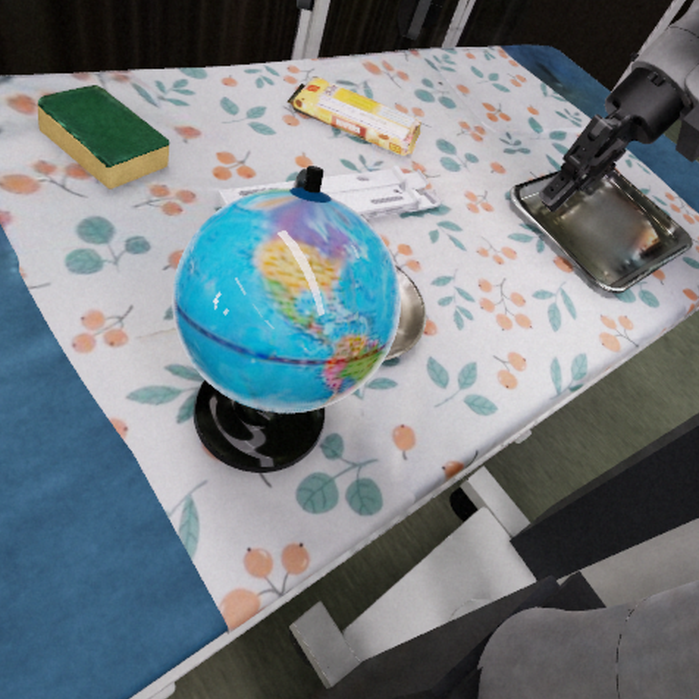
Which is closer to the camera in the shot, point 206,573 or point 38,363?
point 206,573

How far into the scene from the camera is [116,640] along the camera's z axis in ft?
1.226

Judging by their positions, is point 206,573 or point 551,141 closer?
point 206,573

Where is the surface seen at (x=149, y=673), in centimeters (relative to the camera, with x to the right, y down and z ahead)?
(-12.3, 19.9, 36.9)

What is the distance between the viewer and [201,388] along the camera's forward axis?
0.469m

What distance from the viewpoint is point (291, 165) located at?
2.192 ft

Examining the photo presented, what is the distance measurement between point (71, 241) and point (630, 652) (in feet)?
1.751

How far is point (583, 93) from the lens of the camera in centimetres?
102.4

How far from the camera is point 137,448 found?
439 mm

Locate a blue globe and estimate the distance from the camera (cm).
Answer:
(284,353), 29.7 cm

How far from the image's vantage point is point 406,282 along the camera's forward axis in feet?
1.945

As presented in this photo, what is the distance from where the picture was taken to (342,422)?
1.624ft

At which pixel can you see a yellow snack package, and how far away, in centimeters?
(388, 132), 72.1 centimeters

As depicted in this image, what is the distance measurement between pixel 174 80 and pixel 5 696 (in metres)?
0.647

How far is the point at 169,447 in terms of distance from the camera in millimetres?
446

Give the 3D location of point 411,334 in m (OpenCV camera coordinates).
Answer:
(0.064, -0.017, 0.557)

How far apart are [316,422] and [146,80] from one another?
0.502 m

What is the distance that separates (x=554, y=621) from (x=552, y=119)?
83.1 cm

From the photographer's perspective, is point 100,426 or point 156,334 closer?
point 100,426
